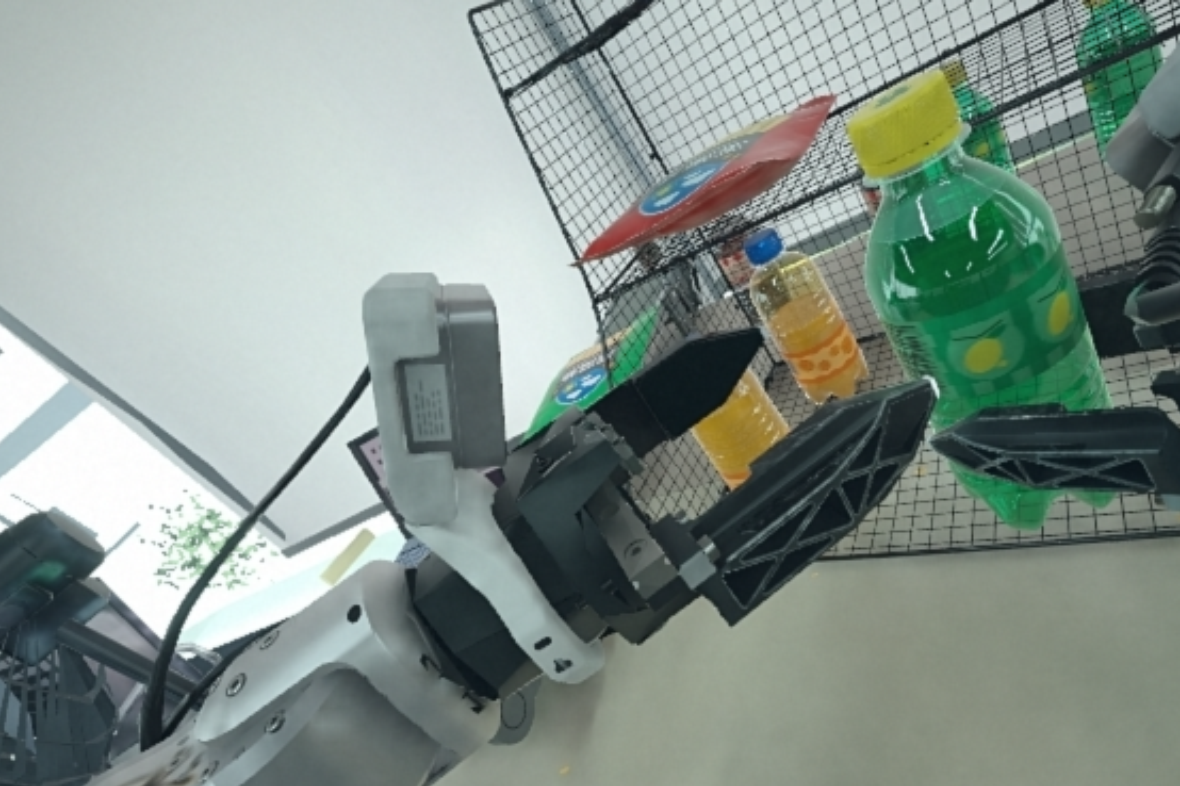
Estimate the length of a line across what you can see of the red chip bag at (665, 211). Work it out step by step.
Actual size ≈ 21.2 cm
Edges: (573, 267), (828, 114)
Size in the image = √((828 − 573)² + (267 − 114)²) = 297 px
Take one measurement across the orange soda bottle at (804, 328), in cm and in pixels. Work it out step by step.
Actual size ≈ 5.9 cm
Edges: (775, 344), (839, 309)
Size in the image = √((839 − 775)² + (344 − 309)²) = 73 px
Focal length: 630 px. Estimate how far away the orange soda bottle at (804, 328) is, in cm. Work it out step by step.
Depth = focal length × actual size ÷ size in the image = 630 × 5.9 ÷ 73 = 50.9 cm
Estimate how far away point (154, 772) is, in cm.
15.4
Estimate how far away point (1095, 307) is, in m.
0.22
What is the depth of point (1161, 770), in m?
0.26
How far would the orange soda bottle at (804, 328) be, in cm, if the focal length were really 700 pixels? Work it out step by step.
Depth = focal length × actual size ÷ size in the image = 700 × 5.9 ÷ 73 = 56.6 cm
